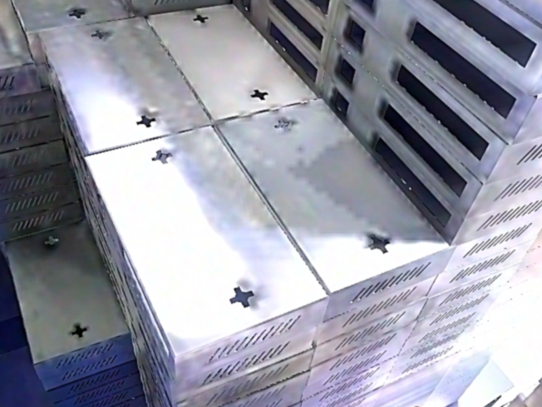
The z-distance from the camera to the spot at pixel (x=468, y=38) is 282 millimeters.
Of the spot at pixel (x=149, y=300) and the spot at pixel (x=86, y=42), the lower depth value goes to the spot at pixel (x=149, y=300).
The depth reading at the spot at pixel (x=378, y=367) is 441 millimeters.
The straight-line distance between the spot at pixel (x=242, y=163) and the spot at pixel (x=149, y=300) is 124 millimeters.
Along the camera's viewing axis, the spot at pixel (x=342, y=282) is 312 millimeters out.
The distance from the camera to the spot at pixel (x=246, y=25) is 511 millimeters.
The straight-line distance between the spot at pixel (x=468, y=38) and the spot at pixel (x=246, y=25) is 271 millimeters.
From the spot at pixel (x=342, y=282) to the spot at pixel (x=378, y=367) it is 163 millimeters.
